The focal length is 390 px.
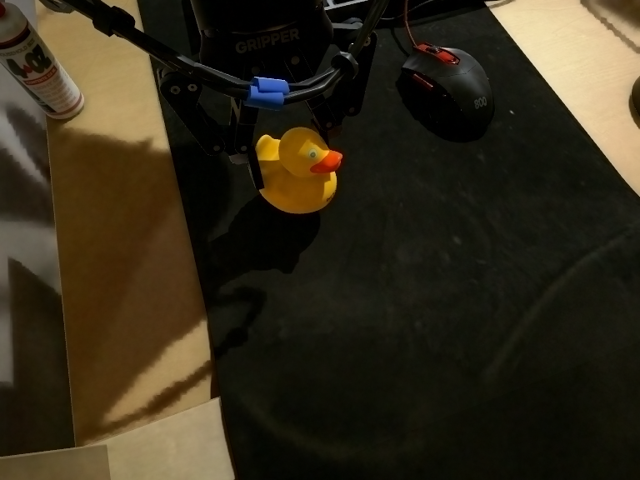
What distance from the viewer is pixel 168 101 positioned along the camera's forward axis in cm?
23.6

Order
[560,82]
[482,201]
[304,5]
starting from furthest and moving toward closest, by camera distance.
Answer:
1. [560,82]
2. [482,201]
3. [304,5]

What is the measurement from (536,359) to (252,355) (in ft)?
0.685

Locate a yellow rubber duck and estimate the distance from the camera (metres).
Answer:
(292, 157), 0.286 metres

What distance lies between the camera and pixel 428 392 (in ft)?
0.908

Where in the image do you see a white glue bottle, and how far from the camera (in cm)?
[34, 72], 35.6 cm

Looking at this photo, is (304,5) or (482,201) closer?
(304,5)

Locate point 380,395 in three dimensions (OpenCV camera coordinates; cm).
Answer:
(4.3, 10.9, 27.6)

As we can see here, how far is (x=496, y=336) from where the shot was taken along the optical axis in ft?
0.956

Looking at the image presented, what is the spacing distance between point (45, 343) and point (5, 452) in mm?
242

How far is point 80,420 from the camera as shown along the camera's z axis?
291mm

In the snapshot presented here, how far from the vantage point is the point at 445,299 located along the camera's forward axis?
0.309 meters

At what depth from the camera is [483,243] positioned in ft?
1.126

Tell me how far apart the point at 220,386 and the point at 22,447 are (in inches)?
25.58

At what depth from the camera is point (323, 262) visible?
0.339 m

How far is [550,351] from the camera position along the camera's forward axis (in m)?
0.287

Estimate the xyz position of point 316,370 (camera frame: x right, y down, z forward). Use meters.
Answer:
(-0.003, 0.094, 0.284)

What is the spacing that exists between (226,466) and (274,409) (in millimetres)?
47

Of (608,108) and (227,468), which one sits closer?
(227,468)
